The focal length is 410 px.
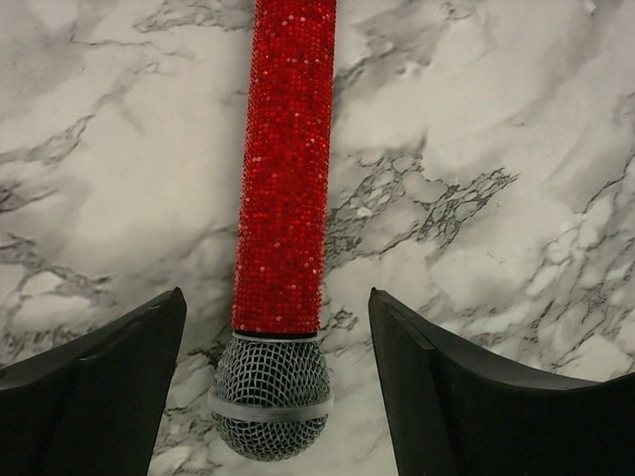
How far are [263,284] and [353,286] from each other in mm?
65

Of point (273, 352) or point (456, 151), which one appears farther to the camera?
point (456, 151)

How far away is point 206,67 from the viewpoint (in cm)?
21.5

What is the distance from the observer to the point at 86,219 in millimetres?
201

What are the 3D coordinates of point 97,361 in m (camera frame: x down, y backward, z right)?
(0.027, -0.088, -0.048)

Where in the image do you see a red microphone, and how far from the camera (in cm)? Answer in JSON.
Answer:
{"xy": [287, 225], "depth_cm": 17.0}

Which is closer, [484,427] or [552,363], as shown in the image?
[484,427]

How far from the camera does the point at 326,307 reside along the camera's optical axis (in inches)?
8.43

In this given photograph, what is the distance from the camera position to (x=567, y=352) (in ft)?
0.756

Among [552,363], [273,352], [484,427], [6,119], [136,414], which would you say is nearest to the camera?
[484,427]

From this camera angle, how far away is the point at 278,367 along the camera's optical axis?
161 millimetres

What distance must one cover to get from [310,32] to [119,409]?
16.4 centimetres

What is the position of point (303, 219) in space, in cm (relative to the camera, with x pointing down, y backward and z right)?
(-0.8, -17.3, -0.6)

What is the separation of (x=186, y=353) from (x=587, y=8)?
30.6 cm

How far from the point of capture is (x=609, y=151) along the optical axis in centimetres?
24.3

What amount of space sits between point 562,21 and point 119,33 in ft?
0.828

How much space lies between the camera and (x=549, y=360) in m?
0.229

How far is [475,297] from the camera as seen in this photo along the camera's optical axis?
0.740 feet
